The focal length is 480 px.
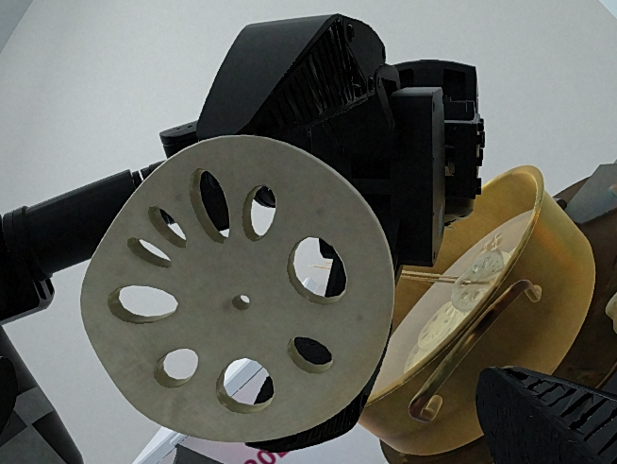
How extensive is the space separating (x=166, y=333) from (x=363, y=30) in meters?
0.104

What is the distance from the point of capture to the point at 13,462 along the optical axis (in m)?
0.265

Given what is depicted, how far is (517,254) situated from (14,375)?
0.314 m

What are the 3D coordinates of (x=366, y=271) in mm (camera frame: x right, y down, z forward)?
(12, 8, 102)

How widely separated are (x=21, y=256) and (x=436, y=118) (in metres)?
0.467

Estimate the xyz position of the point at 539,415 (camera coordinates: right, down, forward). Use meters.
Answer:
(0.034, 0.027, 0.062)

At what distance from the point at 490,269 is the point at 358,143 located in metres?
0.322

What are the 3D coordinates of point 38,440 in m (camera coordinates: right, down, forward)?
(-0.199, 0.161, 0.299)

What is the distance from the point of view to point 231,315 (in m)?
0.105

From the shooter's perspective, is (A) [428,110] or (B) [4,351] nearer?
(A) [428,110]

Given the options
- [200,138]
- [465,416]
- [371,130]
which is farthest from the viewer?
[465,416]

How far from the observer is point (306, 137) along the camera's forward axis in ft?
0.943

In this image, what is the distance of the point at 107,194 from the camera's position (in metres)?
0.504

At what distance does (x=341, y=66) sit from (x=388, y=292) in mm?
61

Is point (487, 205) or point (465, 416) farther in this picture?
point (487, 205)

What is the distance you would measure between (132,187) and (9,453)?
0.321m

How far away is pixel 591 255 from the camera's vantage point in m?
0.373

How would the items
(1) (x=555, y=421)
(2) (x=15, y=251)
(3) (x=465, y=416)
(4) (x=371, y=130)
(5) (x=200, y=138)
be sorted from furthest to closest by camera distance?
(2) (x=15, y=251), (3) (x=465, y=416), (4) (x=371, y=130), (5) (x=200, y=138), (1) (x=555, y=421)

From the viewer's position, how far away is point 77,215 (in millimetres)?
491

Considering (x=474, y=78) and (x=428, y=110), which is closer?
(x=428, y=110)

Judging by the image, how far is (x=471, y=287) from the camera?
0.469 meters

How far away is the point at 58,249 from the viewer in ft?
1.601

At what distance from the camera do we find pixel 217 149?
91 mm
